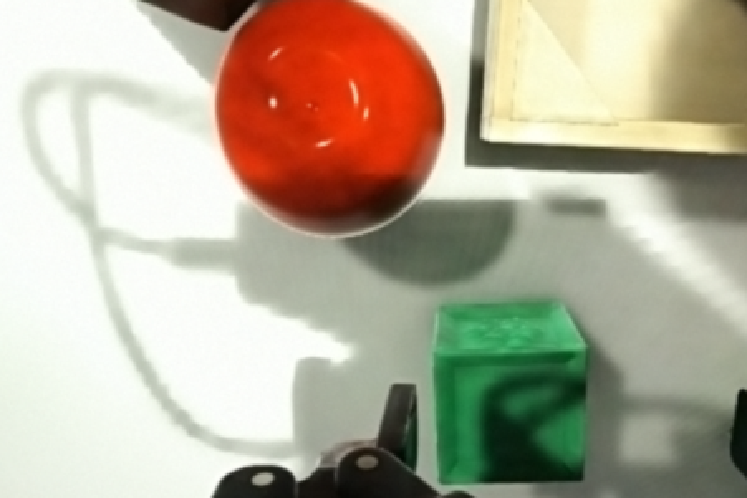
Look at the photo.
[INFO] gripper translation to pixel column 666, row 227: Right: 6cm; up: 4cm; forward: 9cm
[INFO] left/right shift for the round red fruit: Left: 6cm
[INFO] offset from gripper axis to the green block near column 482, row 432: Left: 2cm; down: 3cm
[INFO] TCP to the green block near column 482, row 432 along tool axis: 4cm
